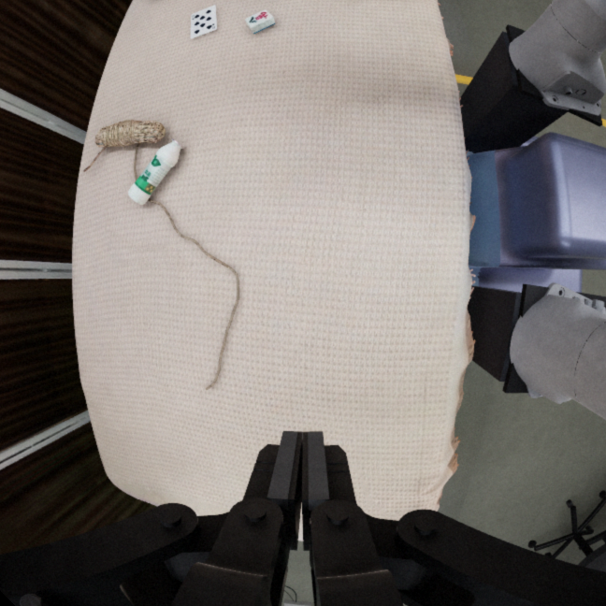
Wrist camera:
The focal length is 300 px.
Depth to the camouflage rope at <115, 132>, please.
About 39.5 centimeters.

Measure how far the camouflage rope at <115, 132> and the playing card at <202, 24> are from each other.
About 27.4 centimeters.

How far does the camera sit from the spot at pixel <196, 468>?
About 49.0 centimeters.

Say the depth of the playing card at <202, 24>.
About 38.7 centimeters.

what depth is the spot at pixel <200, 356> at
About 45.7 centimeters.

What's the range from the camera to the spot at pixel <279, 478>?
About 7.1 centimeters.

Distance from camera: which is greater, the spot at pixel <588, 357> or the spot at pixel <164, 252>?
The spot at pixel <164, 252>.

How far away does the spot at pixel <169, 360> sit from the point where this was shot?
About 46.7 centimeters.

